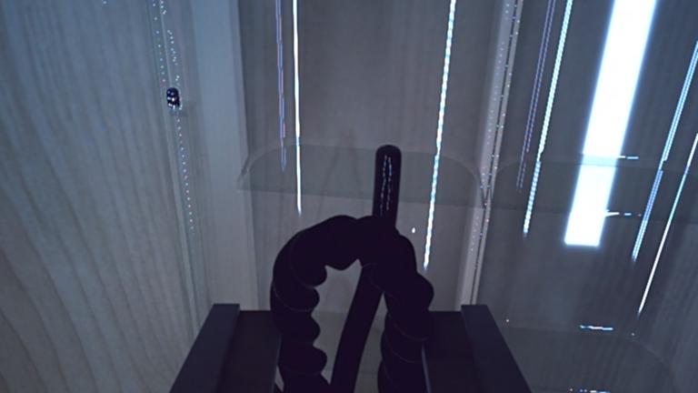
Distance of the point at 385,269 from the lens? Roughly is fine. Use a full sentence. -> The point at 385,269 has a depth from the camera of 11 cm.
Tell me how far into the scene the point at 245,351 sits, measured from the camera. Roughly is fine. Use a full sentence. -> In camera coordinates, the point at 245,351 has a depth of 12 cm.
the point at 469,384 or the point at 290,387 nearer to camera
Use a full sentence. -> From the camera's viewpoint, the closer of the point at 469,384 and the point at 290,387 is the point at 469,384.
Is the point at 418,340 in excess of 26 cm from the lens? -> no
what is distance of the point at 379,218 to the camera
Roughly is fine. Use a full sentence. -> The distance between the lens and the point at 379,218 is 11 cm.
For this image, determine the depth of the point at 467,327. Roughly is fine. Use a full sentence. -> The distance between the lens and the point at 467,327 is 12 cm.
